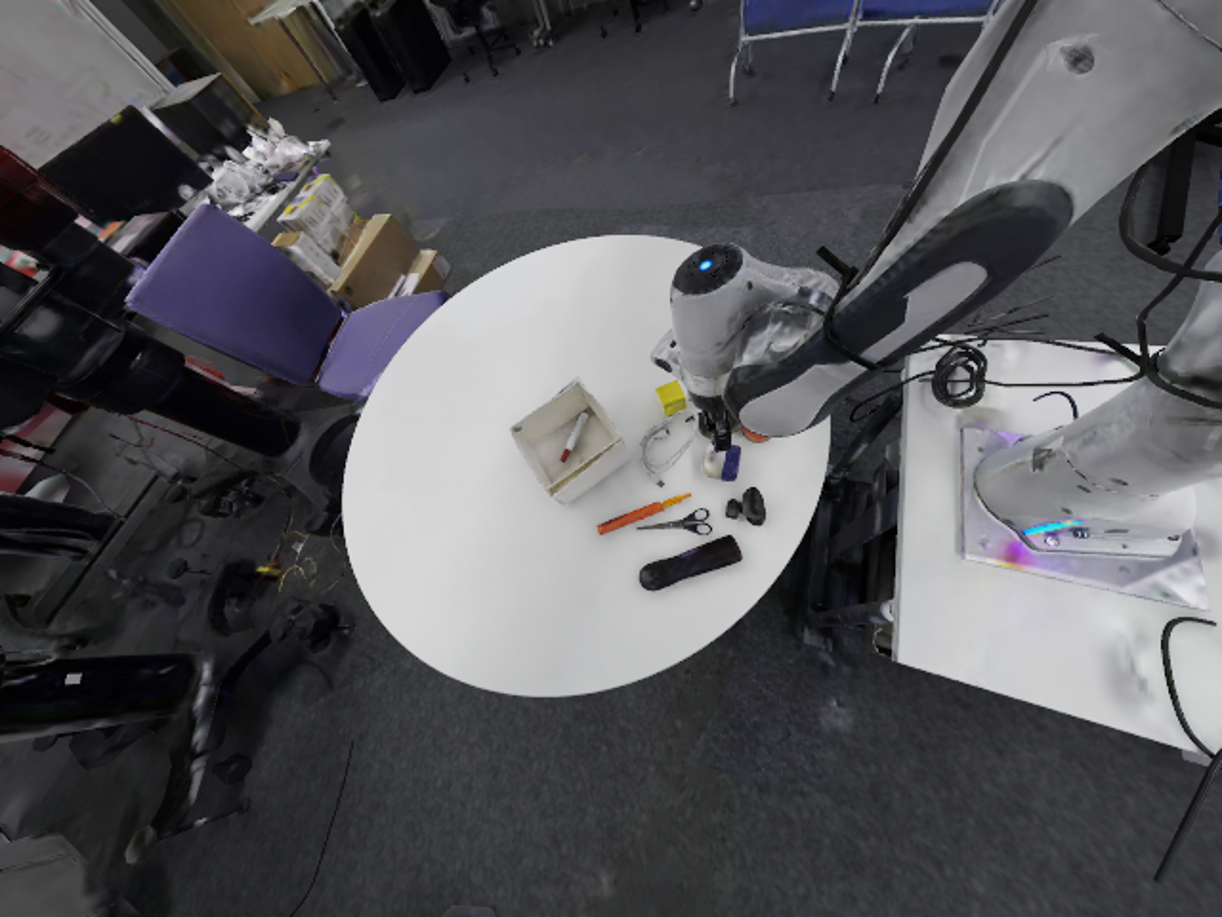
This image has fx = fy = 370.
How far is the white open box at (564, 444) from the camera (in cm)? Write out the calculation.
Real span: about 19.7 cm
Endpoints: (531, 469), (608, 414)
Span in the image = sqrt((608 - 531)^2 + (469 - 414)^2) = 95 px
Depth = focal length * real span / span in the image = 370 * 19.7 / 95 = 76.7 cm
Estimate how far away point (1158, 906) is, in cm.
83.1
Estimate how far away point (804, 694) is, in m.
1.139
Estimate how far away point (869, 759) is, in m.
1.044
